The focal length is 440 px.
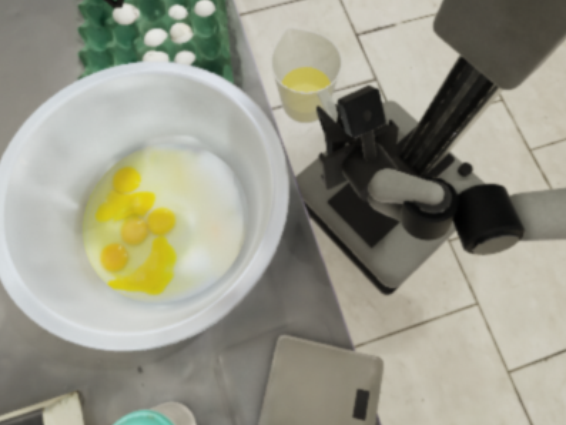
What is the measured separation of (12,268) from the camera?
0.568m

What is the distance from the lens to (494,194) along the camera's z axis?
1.480 ft

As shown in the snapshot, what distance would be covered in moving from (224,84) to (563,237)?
47.0 centimetres

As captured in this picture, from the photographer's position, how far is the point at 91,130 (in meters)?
0.693

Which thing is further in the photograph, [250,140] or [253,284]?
[250,140]

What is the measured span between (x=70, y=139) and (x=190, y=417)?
1.479 feet

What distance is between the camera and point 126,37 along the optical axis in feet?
2.640

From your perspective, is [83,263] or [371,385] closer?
[371,385]

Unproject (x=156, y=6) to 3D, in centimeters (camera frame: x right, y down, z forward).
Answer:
(-24.0, -39.0, 81.4)

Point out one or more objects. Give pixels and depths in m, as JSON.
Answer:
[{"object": "large white bowl", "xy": [196, 208], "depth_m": 0.734}, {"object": "kitchen scale", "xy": [324, 401], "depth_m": 0.650}, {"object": "clear plastic measuring cup", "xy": [315, 57], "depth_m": 0.622}]

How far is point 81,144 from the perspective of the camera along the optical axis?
695 millimetres

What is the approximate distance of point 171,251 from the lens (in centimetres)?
71.5

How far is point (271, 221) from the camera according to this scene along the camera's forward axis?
0.573 m

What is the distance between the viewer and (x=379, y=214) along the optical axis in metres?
1.351

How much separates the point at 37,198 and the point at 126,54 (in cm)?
30.4

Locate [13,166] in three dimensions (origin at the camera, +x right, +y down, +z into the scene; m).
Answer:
(-0.370, -0.065, 0.606)

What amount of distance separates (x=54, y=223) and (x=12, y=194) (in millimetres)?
84

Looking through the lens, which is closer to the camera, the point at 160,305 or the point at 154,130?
the point at 160,305
